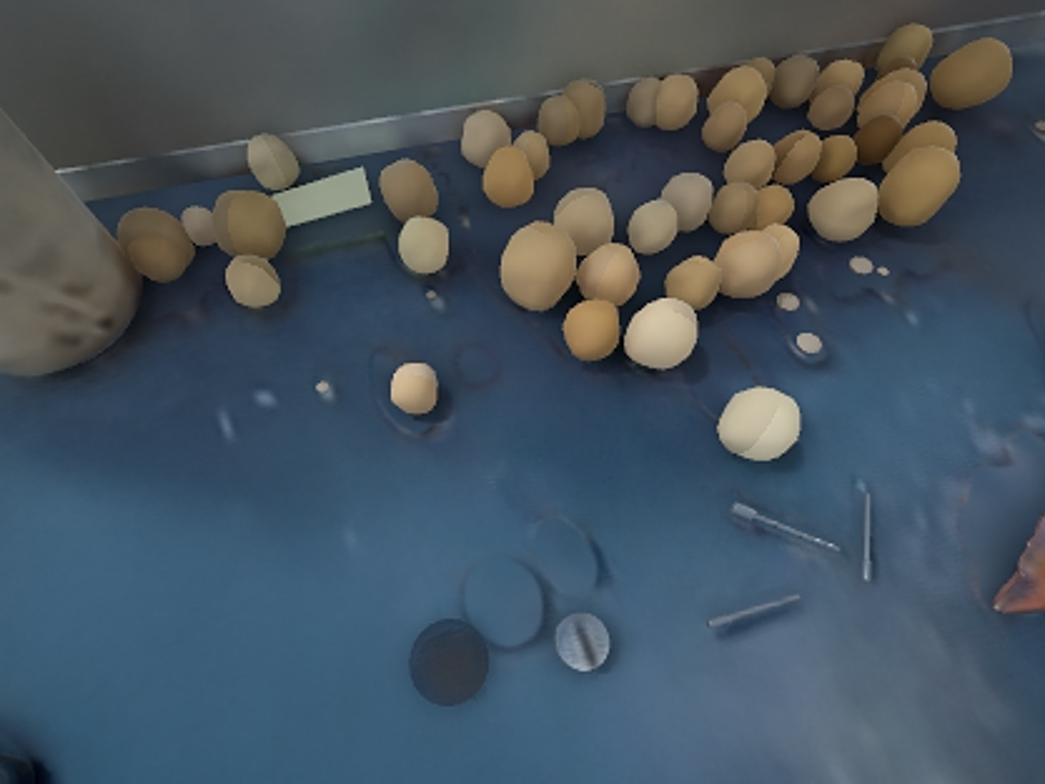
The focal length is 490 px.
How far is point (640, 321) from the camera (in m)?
0.221
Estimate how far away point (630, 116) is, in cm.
31.2
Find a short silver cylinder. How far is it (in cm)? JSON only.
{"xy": [585, 634], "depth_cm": 18.3}
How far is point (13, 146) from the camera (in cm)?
18.0
